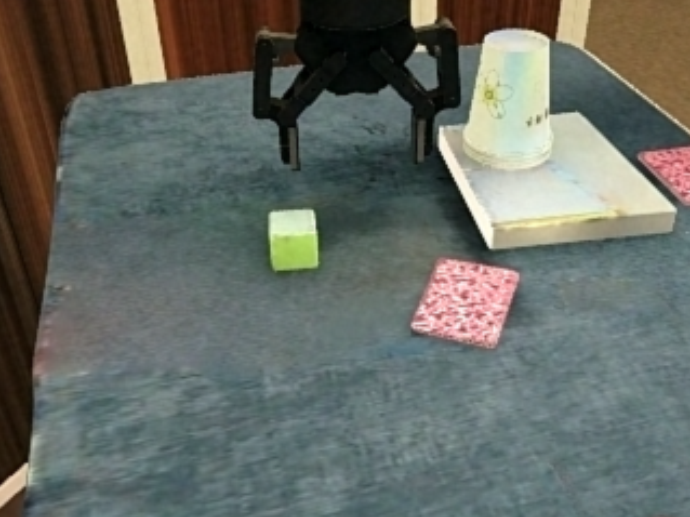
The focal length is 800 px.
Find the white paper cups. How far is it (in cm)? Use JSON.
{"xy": [509, 120], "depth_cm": 68.2}
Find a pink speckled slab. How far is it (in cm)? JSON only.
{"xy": [459, 306], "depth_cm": 58.1}
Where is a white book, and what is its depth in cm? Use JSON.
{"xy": [563, 195], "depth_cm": 66.6}
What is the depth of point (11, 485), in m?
1.331
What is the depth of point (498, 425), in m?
0.495
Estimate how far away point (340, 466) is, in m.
0.475
